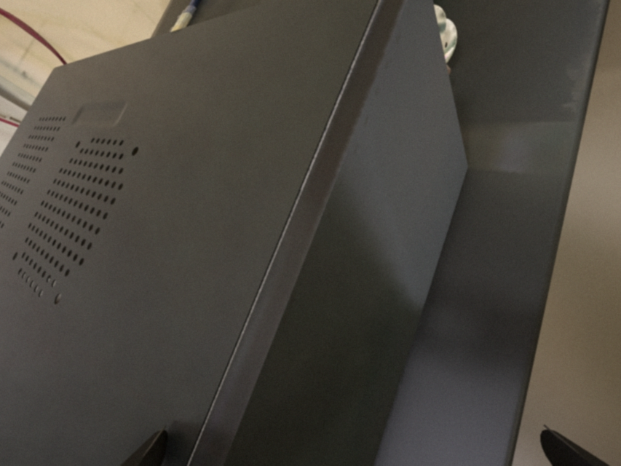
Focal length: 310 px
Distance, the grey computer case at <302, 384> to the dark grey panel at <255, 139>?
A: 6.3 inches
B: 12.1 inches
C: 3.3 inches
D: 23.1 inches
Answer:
C
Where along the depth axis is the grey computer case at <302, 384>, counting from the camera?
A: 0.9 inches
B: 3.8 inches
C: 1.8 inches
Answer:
B
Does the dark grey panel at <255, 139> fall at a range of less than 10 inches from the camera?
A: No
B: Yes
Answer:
B
